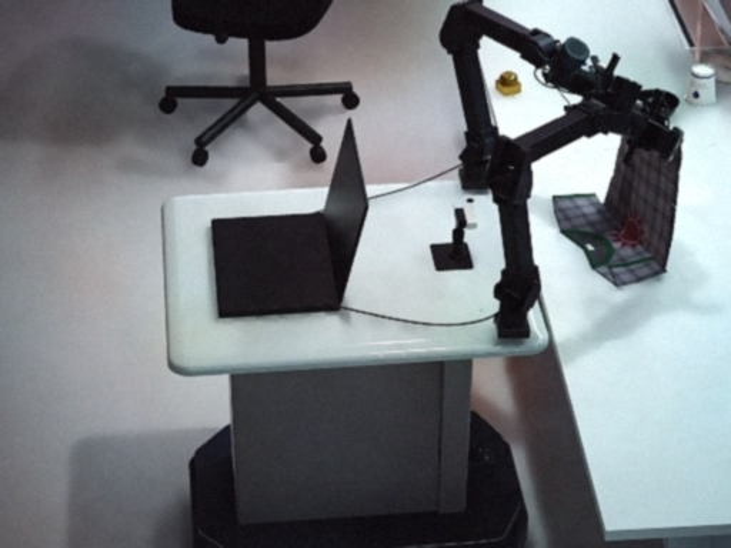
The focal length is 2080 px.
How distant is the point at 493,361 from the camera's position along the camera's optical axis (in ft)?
18.273

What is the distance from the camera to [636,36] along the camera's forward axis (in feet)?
18.148

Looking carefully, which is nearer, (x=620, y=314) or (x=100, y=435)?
(x=620, y=314)

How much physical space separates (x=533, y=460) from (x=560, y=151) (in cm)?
78.6

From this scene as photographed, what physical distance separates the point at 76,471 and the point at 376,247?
106.7 cm

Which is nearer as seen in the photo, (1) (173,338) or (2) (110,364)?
(1) (173,338)

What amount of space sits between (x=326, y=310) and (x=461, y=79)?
0.680 metres

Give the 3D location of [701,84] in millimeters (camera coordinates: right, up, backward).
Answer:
(834, 469, -5174)

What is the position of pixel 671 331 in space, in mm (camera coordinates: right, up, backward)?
(642, -121, -4371)

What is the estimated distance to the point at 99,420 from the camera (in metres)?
5.360

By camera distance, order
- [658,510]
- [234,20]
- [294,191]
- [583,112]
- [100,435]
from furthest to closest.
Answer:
1. [234,20]
2. [100,435]
3. [294,191]
4. [583,112]
5. [658,510]

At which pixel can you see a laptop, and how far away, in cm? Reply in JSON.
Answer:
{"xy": [304, 276], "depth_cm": 451.6}

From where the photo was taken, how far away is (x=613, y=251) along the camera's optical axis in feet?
15.174

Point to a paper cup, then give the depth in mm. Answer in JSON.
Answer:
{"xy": [704, 79], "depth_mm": 5167}

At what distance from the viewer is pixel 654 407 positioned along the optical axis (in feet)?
13.611

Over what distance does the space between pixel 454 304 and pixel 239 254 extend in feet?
1.637

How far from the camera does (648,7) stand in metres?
5.677

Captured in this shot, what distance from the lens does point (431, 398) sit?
4649 mm

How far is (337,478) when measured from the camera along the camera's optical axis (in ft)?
15.568
